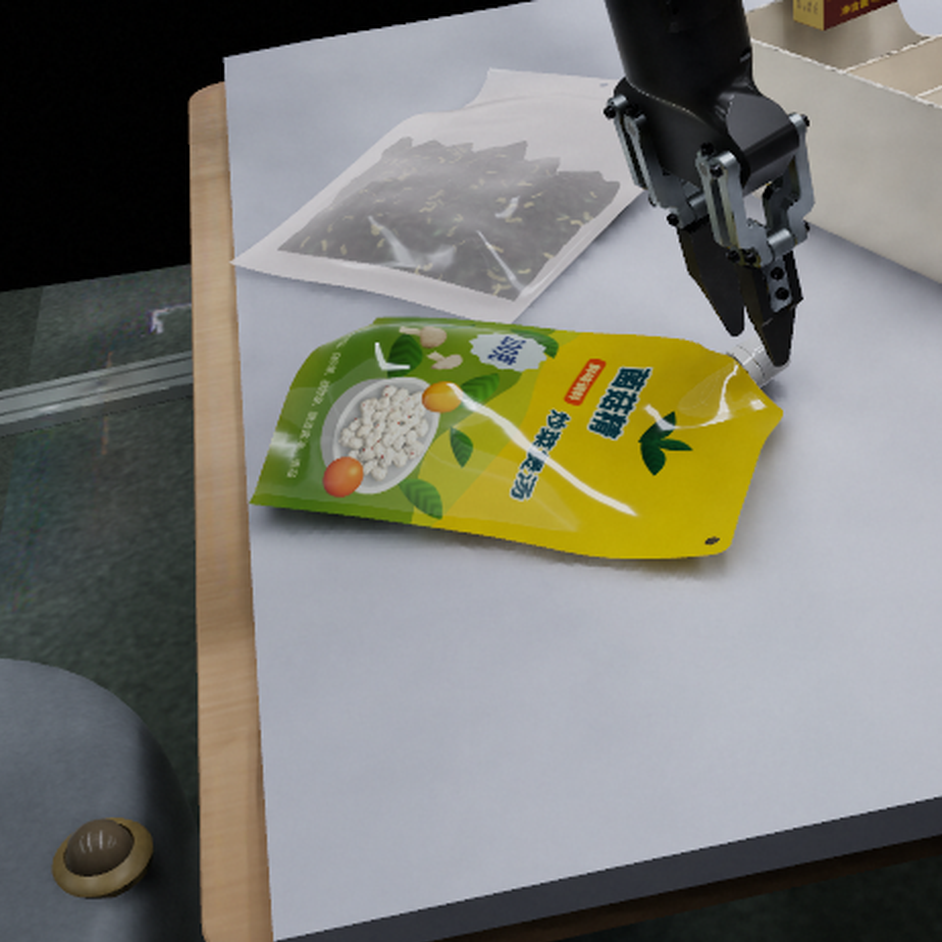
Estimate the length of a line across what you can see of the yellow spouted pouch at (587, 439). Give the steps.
Real span ~ 20.0 cm
Edges: (286, 395), (756, 465)
Apparent span = sqrt((756 - 286)**2 + (465 - 395)**2) = 475 px
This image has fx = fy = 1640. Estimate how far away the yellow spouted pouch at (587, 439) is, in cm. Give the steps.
Depth = focal length * real span / apparent span = 1640 * 20.0 / 475 = 69.1 cm
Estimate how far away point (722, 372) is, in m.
0.697
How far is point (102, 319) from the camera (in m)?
2.182
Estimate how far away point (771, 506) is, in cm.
64.7
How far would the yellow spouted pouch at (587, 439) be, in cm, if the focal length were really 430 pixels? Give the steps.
Depth = focal length * real span / apparent span = 430 * 20.0 / 475 = 18.1 cm
